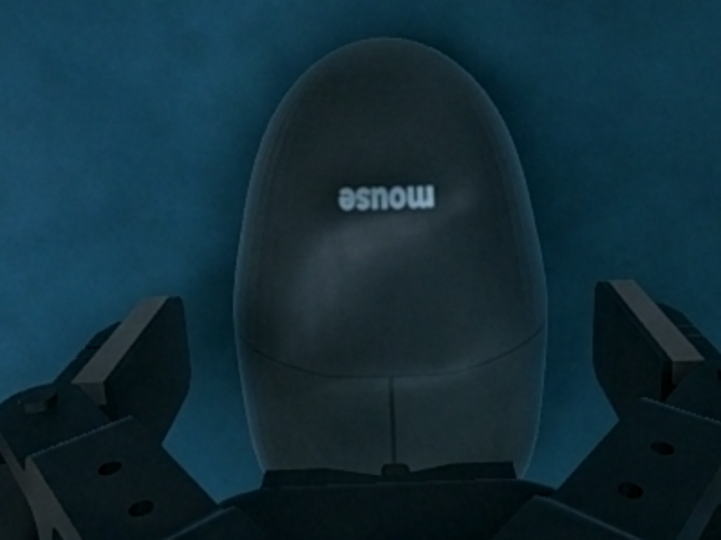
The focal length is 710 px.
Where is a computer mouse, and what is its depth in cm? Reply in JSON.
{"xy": [365, 192], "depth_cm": 12.8}
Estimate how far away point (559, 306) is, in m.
0.17
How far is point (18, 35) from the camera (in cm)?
15.3
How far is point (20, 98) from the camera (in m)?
0.16
